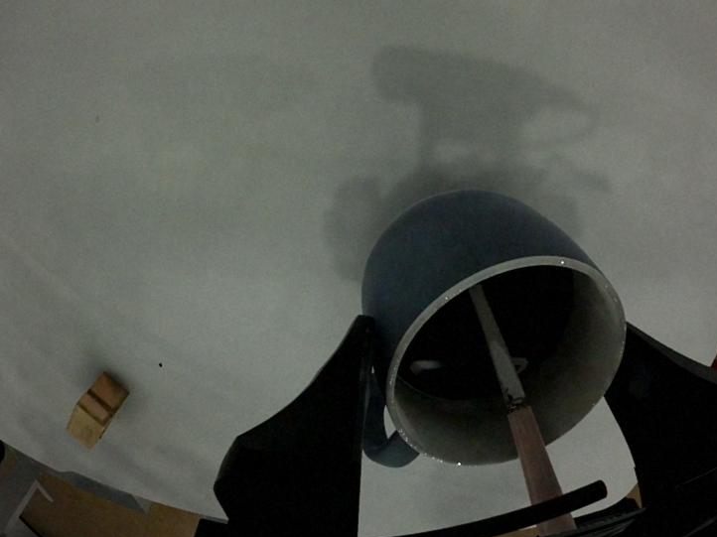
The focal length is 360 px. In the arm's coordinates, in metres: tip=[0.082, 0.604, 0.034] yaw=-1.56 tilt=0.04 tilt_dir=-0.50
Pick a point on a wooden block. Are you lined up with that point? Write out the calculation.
Wooden block: pixel (82, 415)
Spot straight below the gripper: (489, 334)
Gap right in the image ≈ -0.264 m
Gap up in the image ≈ -0.126 m
Image right, in the arm's axes = (cos(yaw), sin(yaw)) = (cos(-1.56), sin(-1.56)) = (0.011, -1.000)
Image up, in the arm's axes = (-sin(yaw), cos(yaw)) = (1.000, 0.011)
Move = gap right × image right + gap up × image up = -0.264 × (0.011, -1.000) + (-0.126) × (1.000, 0.011) = (-0.129, 0.263) m
Target = tip + move = (0.082, 0.604) + (-0.129, 0.263) = (-0.047, 0.867) m
Length of the move = √((-0.129)² + 0.263²) = 0.293 m
Lined up (within 0.02 m)? 0.293 ≥ 0.02, so no
